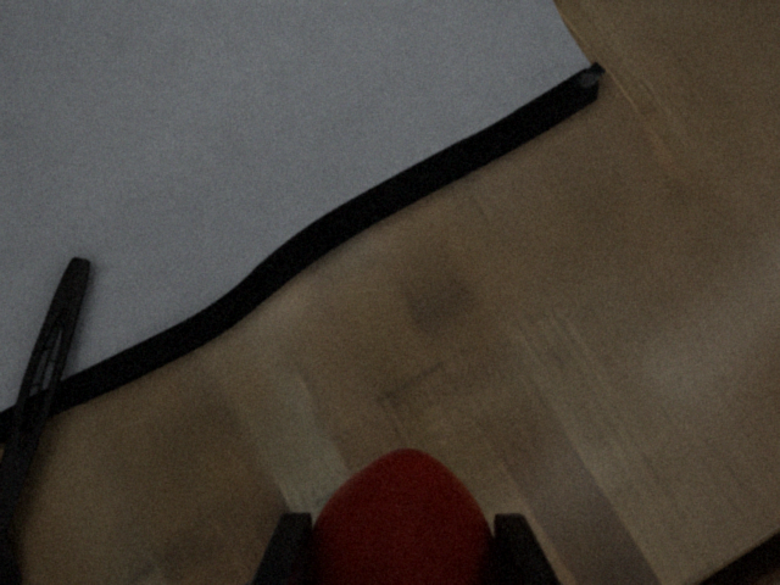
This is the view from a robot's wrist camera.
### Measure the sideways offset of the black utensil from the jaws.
left: 146 mm

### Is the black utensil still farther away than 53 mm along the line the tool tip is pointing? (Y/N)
Y

